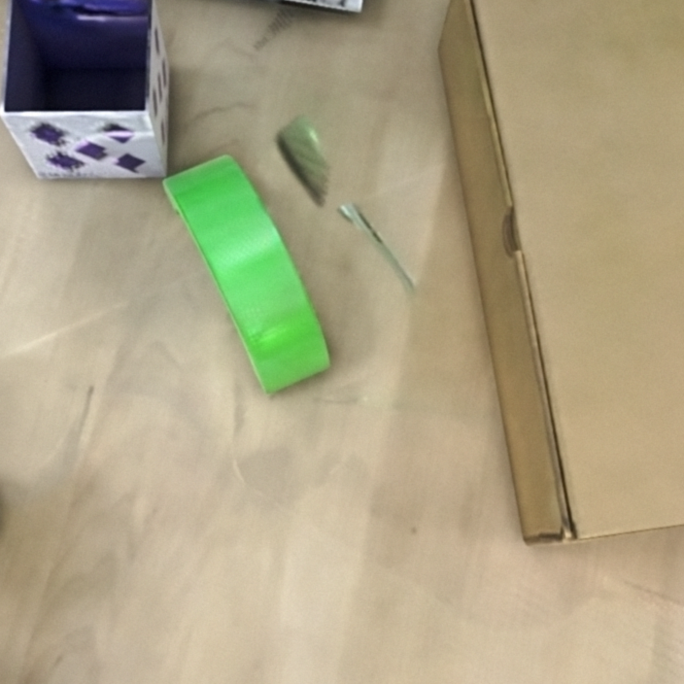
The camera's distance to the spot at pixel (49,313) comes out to 51.0 cm.
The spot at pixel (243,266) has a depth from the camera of 45.0 cm.
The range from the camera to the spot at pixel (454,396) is 51.0 cm.
